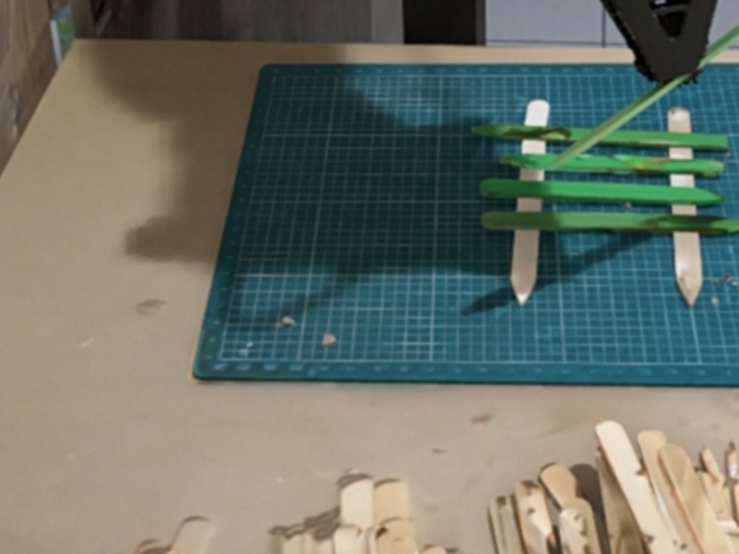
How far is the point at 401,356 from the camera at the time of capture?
1.959ft

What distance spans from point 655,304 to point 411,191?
0.400 feet

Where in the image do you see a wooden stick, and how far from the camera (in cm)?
[690,502], 51.4 cm

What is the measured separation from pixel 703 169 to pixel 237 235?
200 mm

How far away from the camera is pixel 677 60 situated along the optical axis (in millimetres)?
544

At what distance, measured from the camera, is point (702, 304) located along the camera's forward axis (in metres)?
0.612

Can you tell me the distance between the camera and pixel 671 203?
0.657m

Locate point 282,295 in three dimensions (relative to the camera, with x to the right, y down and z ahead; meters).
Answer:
(-0.034, 0.007, 0.627)

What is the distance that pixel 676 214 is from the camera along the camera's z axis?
0.649 m

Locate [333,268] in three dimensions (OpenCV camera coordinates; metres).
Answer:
(-0.015, -0.004, 0.639)

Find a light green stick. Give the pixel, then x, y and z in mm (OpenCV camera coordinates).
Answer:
(596, 135), at (80, -50, 552)

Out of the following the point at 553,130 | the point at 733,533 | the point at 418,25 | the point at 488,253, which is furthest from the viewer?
the point at 418,25

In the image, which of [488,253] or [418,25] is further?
[418,25]

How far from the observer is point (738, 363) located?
586 mm

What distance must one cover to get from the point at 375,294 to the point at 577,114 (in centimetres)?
15.2

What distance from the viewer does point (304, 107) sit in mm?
731

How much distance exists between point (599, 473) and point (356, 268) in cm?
15.6

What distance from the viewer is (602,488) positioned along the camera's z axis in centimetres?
51.9

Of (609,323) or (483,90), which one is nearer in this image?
(609,323)
